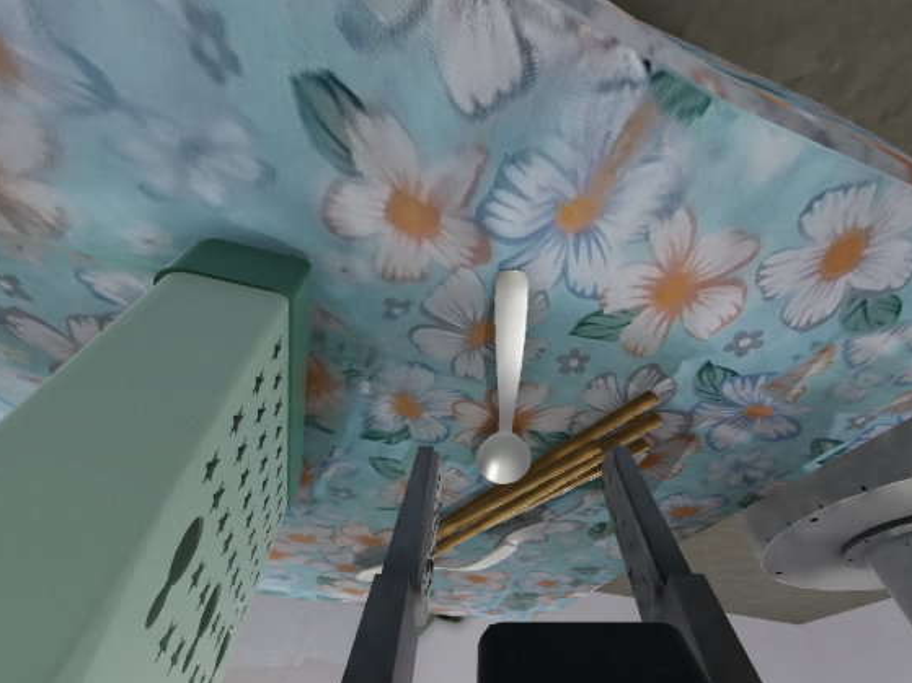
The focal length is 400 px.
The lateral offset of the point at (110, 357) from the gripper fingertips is 11.8 cm left.
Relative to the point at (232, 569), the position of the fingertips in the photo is higher.
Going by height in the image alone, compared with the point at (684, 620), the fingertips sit higher.
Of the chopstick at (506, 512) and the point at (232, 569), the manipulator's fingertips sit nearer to the point at (232, 569).
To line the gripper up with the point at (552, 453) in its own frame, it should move 3.2 cm right and 10.5 cm down.
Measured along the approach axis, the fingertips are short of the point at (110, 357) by 0.7 cm.
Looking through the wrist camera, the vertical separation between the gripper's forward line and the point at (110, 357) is 3.5 cm up.
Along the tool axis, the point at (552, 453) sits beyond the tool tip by 10.6 cm.
